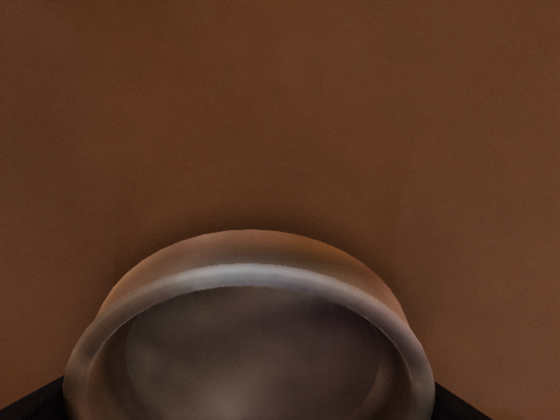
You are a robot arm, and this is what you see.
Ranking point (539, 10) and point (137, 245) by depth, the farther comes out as point (137, 245).
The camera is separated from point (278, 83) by 9.1 cm.
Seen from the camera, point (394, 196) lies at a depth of 10.4 cm.
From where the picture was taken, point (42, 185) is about 10.0 cm away.
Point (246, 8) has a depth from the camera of 8.4 cm.
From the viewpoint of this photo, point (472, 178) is 10.2 cm away.
